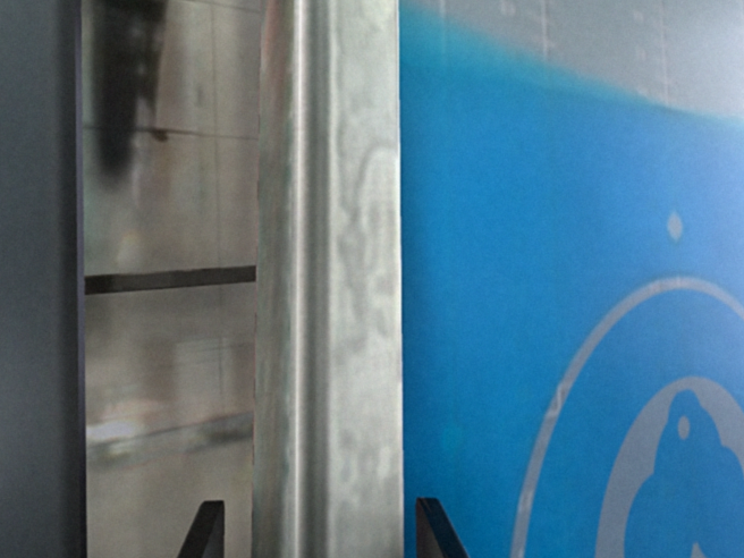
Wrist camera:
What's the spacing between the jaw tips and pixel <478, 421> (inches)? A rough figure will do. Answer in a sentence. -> From the fingertips, the distance to pixel <478, 421> comes to 3 inches.
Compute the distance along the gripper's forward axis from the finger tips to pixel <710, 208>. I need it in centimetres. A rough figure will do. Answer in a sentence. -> The along-axis distance from the fingertips to pixel <710, 208> works out to 11 centimetres.
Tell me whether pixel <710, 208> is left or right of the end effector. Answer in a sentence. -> To center on pixel <710, 208>, the arm must translate right.
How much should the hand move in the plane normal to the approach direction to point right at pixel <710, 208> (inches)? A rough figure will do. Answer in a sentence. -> To center pixel <710, 208> on the tool axis, the gripper moves 9 inches to the right and 4 inches up.
